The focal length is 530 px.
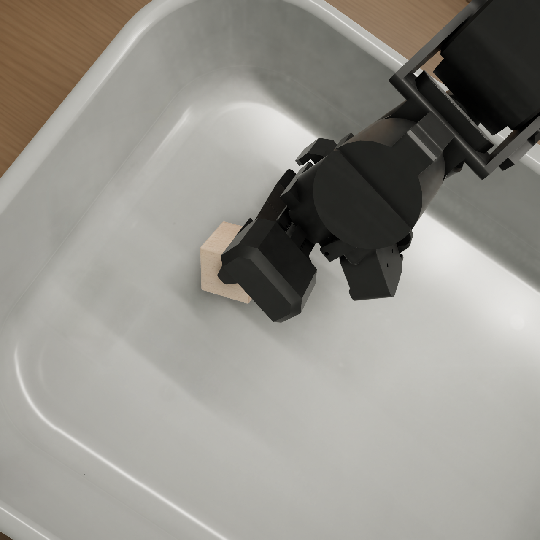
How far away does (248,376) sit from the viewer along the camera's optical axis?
19.54 inches

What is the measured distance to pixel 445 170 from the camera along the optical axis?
0.300m

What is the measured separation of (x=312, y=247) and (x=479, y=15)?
182mm

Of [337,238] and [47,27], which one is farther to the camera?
[47,27]

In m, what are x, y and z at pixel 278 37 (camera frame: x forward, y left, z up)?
(0.477, -0.008, 0.208)

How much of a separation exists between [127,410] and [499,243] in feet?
1.297

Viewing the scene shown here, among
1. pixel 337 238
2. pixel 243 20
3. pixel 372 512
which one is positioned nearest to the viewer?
pixel 337 238

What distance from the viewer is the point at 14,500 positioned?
1.235ft

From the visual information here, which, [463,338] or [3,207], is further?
[463,338]

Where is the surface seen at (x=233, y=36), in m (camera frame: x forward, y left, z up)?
(0.477, 0.032, 0.209)

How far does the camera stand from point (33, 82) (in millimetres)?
506

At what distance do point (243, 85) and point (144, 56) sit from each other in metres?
0.119

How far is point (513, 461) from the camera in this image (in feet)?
1.701

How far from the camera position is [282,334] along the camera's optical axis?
1.657ft

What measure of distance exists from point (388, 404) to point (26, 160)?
37.8 cm

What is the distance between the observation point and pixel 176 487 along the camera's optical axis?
1.564ft

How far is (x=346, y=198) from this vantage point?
0.275 meters

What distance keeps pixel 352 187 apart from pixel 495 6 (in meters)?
0.119

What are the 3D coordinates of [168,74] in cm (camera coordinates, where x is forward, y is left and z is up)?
(47.4, 9.0, 17.4)

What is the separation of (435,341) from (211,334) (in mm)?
219

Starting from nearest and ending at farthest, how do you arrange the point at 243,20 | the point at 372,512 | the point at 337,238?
1. the point at 337,238
2. the point at 243,20
3. the point at 372,512

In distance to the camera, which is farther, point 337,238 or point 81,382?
point 81,382

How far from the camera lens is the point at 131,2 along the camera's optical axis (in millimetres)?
528
